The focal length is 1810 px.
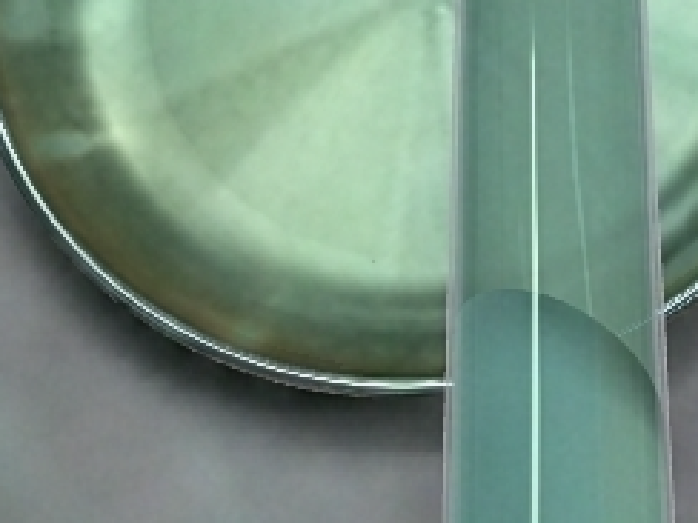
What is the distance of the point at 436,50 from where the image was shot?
284 mm

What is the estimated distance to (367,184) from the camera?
0.280m

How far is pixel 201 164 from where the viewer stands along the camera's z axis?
285mm

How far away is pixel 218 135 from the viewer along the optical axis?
286 mm

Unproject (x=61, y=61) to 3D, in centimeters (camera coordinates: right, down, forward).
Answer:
(-4.4, -3.1, 29.0)

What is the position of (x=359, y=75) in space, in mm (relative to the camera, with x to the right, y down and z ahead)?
(2, -29, 285)

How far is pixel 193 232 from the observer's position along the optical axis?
0.923 feet

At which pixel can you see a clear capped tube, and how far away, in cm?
[585, 258], 16.1 cm

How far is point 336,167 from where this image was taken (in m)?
0.281

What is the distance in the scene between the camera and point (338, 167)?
0.281 metres

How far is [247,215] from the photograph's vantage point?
11.10 inches
